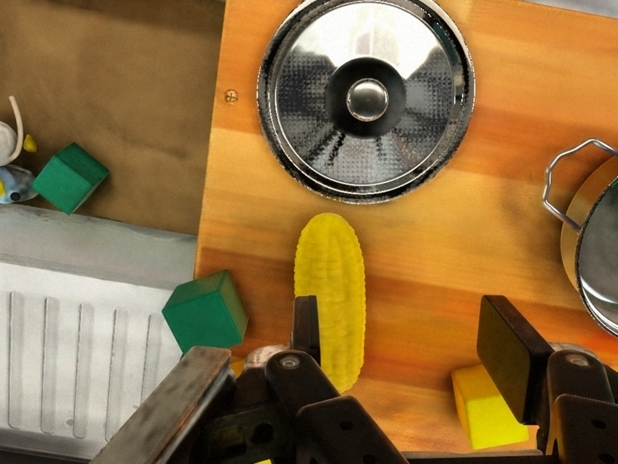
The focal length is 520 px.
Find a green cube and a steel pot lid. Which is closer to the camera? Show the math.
Green cube: at (80, 177), depth ≈ 32.4 cm
Steel pot lid: at (362, 70), depth ≈ 23.0 cm
Depths: 23.0 < 32.4
Closer to the camera: steel pot lid
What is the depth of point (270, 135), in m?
0.240
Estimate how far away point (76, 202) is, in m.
0.332
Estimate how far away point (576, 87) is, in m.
0.235
